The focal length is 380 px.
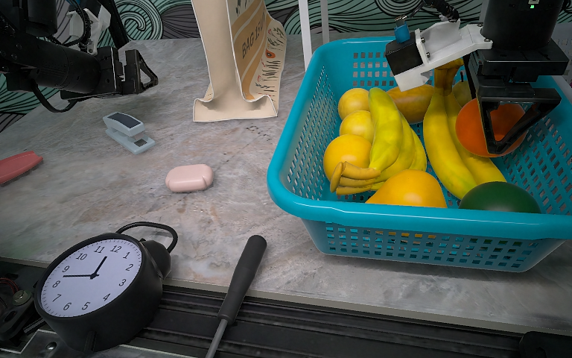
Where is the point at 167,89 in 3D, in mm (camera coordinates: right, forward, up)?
(-230, 741, 173)

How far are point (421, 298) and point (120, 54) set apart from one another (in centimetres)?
90.0

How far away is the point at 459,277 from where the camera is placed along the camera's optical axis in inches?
13.73

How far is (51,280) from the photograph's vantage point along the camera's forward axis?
0.34m

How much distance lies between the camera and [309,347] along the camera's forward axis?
0.31 metres

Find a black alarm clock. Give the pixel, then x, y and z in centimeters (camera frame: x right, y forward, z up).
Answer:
(83, 311), at (-16.4, 30.9, -10.7)

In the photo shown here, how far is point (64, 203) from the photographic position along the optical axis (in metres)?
0.50

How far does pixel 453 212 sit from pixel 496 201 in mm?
86

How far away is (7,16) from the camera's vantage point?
1.395 ft

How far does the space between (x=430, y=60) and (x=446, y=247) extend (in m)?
0.18

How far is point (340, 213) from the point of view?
281 millimetres

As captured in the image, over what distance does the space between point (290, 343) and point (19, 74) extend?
16.81 inches

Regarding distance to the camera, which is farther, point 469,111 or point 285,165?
point 469,111

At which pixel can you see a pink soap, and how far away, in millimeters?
(180,180), 477 millimeters

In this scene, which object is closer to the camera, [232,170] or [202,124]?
[232,170]

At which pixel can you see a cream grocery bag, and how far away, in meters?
(255, 58), 0.696 meters

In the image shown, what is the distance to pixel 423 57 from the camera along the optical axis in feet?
1.20

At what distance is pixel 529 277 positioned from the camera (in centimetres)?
34.1

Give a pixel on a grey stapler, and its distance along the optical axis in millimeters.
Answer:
(130,127), 548 millimeters

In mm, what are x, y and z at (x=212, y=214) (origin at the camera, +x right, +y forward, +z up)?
(-87, 452, -42)

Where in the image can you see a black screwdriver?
(236, 292)

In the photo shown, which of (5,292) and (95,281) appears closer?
(95,281)
